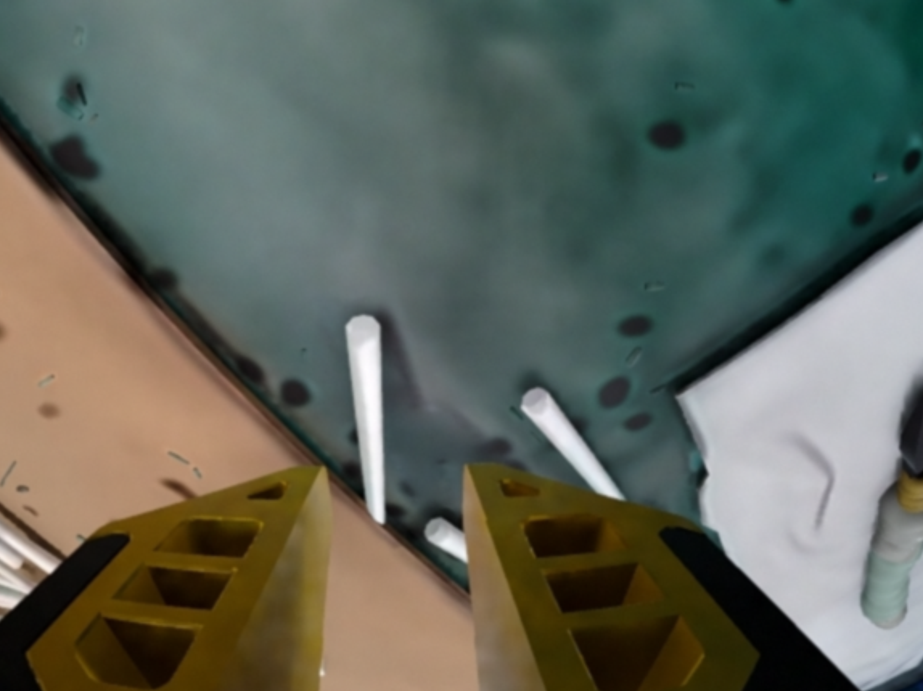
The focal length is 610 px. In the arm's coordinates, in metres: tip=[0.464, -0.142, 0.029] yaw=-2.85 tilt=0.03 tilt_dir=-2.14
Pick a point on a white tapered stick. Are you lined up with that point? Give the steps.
White tapered stick: pixel (367, 429)
Spot straight below the gripper: (391, 398)
Offset right in the picture ≈ -0.005 m
Offset up in the picture ≈ -0.003 m
Picture right, in the arm's axes = (cos(yaw), sin(yaw)) = (cos(-2.85), sin(-2.85)) = (-0.958, -0.287)
Picture up, in the arm's axes = (-sin(yaw), cos(yaw)) = (0.287, -0.958)
Move = offset right × picture right + offset up × picture up = -0.005 × (-0.958, -0.287) + (-0.003) × (0.287, -0.958) = (0.004, 0.004) m
New position = tip + move = (0.464, -0.142) + (0.004, 0.004) = (0.468, -0.138) m
Distance to move = √(0.004² + 0.004²) = 0.006 m
Lined up (within 0.02 m)? 0.006 < 0.02, so yes
